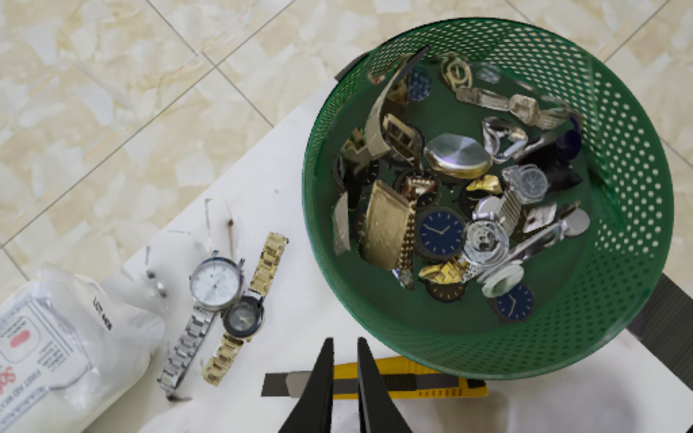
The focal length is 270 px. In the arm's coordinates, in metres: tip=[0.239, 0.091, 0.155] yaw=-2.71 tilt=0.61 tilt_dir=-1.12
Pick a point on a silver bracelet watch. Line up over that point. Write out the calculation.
Silver bracelet watch: pixel (210, 288)
Going straight down, the gripper lands at: (347, 301)
Offset right in the image ~ -0.100 m
Offset up in the image ~ 0.013 m
Image right, in the arm's axes = (cos(yaw), sin(yaw)) = (cos(-2.71), sin(-2.71)) = (-0.908, -0.418)
Image up, in the arm's axes = (-sin(yaw), cos(yaw)) = (0.418, -0.908)
Move = offset right * image right + offset up * image up = -0.100 * (-0.908, -0.418) + 0.013 * (0.418, -0.908) = (0.096, 0.030) m
Goal = tip + move = (0.239, 0.091) + (0.096, 0.030) = (0.335, 0.121) m
Distance to move = sqrt(0.096**2 + 0.030**2) = 0.101 m
Lined up already (within 0.02 m)? 0.101 >= 0.02, so no
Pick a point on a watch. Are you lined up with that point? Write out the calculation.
Watch: pixel (436, 223)
Going straight down, the gripper lands at: (347, 301)
Offset right in the image ~ 0.064 m
Offset up in the image ~ 0.061 m
Image right, in the arm's axes = (cos(yaw), sin(yaw)) = (cos(-2.71), sin(-2.71)) = (-0.908, -0.418)
Image up, in the arm's axes = (-sin(yaw), cos(yaw)) = (0.418, -0.908)
Move = offset right * image right + offset up * image up = 0.064 * (-0.908, -0.418) + 0.061 * (0.418, -0.908) = (-0.033, -0.082) m
Goal = tip + move = (0.239, 0.091) + (-0.033, -0.082) = (0.206, 0.009) m
Distance to move = sqrt((-0.033)**2 + (-0.082)**2) = 0.088 m
Lined up (within 0.02 m)? 0.088 >= 0.02, so no
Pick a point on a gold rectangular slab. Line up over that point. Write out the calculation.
Gold rectangular slab: pixel (381, 242)
Going straight down, the gripper lands at: (347, 301)
Offset right in the image ~ 0.022 m
Offset up in the image ~ 0.046 m
Image right, in the arm's axes = (cos(yaw), sin(yaw)) = (cos(-2.71), sin(-2.71)) = (-0.908, -0.418)
Image up, in the arm's axes = (-sin(yaw), cos(yaw)) = (0.418, -0.908)
Move = offset right * image right + offset up * image up = 0.022 * (-0.908, -0.418) + 0.046 * (0.418, -0.908) = (-0.001, -0.051) m
Goal = tip + move = (0.239, 0.091) + (-0.001, -0.051) = (0.238, 0.040) m
Distance to move = sqrt((-0.001)**2 + (-0.051)**2) = 0.051 m
Lined up already (within 0.02 m)? 0.051 >= 0.02, so no
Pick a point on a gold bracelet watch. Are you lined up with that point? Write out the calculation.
Gold bracelet watch: pixel (237, 320)
Going straight down, the gripper lands at: (347, 301)
Offset right in the image ~ -0.082 m
Offset up in the image ~ -0.012 m
Image right, in the arm's axes = (cos(yaw), sin(yaw)) = (cos(-2.71), sin(-2.71)) = (-0.908, -0.418)
Image up, in the arm's axes = (-sin(yaw), cos(yaw)) = (0.418, -0.908)
Move = offset right * image right + offset up * image up = -0.082 * (-0.908, -0.418) + (-0.012) * (0.418, -0.908) = (0.069, 0.045) m
Goal = tip + move = (0.239, 0.091) + (0.069, 0.045) = (0.308, 0.136) m
Distance to move = sqrt(0.069**2 + 0.045**2) = 0.082 m
Lined up (within 0.02 m)? 0.082 >= 0.02, so no
